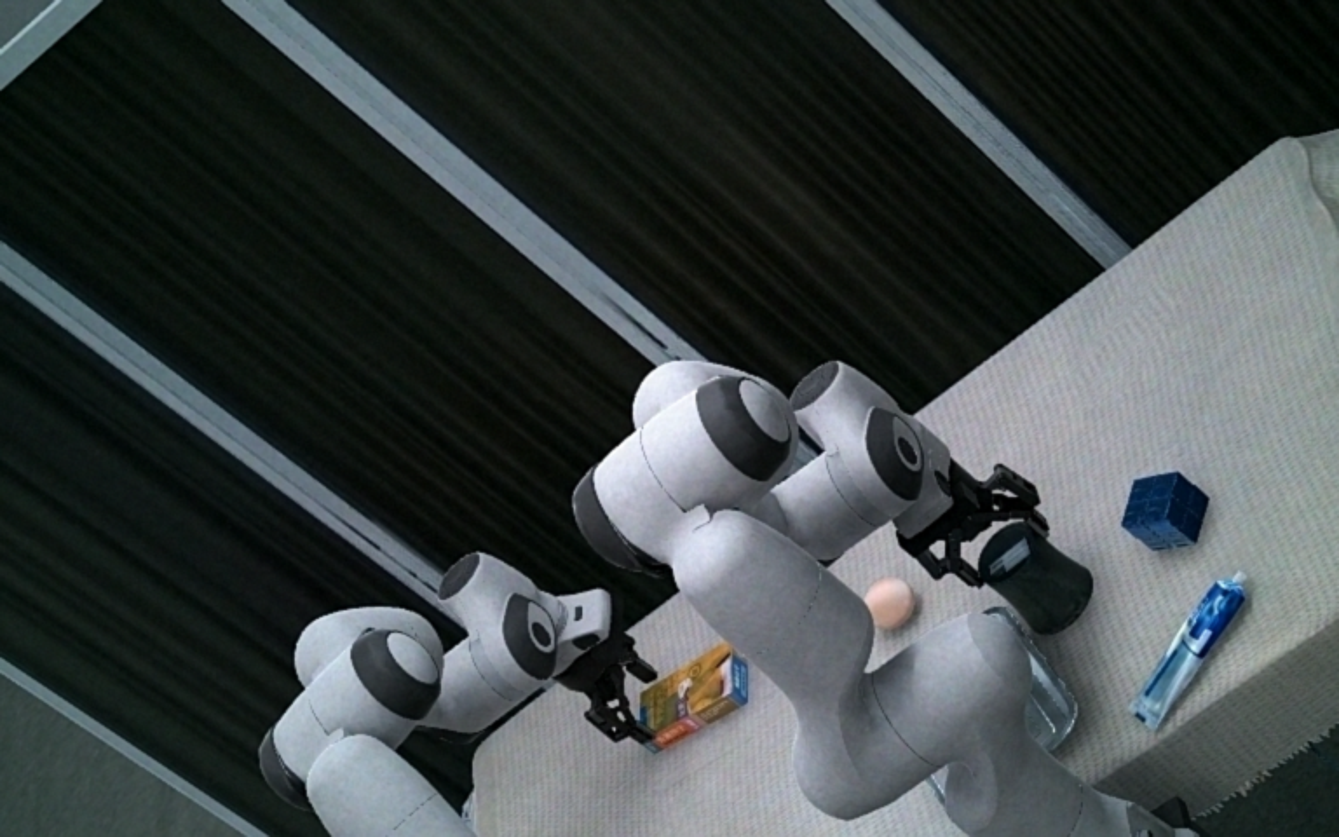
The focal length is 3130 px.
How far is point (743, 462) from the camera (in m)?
2.787
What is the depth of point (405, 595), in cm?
433.5
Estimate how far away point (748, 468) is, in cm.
279.1
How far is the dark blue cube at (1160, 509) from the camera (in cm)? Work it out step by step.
Physical span ≈ 8.2 cm
Opposite edges: (1128, 500), (1202, 521)
Span in the image = √((1202 - 1128)² + (521 - 500)²) = 77 px
Distance = focal length · physical span / span in the image = 3130 · 8.2 / 77 = 333.3 cm
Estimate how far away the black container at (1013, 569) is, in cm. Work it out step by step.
Physical span ≈ 12.7 cm
Opposite edges: (994, 533), (1077, 617)
Span in the image = √((1077 - 994)² + (617 - 533)²) = 118 px
Distance = focal length · physical span / span in the image = 3130 · 12.7 / 118 = 336.9 cm
